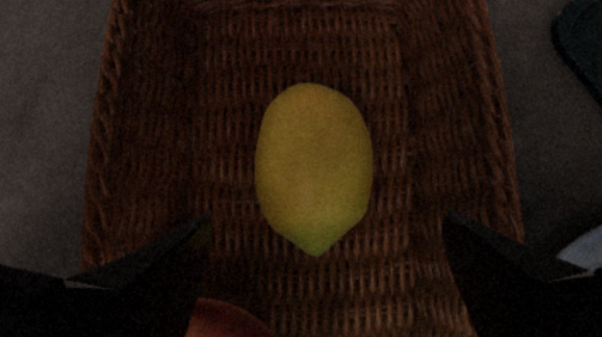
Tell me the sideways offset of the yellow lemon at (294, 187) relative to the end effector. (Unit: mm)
Left 14 millimetres.
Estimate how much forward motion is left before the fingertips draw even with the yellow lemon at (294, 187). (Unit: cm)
2.5 centimetres.
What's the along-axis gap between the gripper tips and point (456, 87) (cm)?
7.0 centimetres.
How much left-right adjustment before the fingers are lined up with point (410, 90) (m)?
Right 0.050 metres.
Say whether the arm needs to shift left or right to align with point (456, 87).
Right.
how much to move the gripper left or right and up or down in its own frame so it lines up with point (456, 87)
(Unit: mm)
Right 64 millimetres, then up 35 millimetres.
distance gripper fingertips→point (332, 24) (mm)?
144 millimetres.
